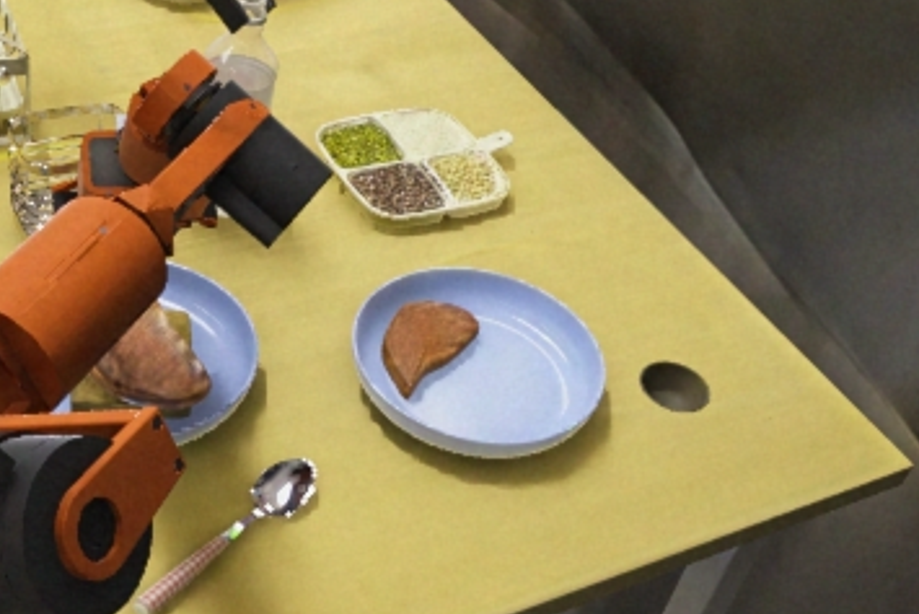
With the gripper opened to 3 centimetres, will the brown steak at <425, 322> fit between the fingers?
No
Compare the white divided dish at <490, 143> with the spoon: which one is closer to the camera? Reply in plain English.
The spoon, by the look of it.
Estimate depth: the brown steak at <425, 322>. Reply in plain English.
About 109.9 centimetres.
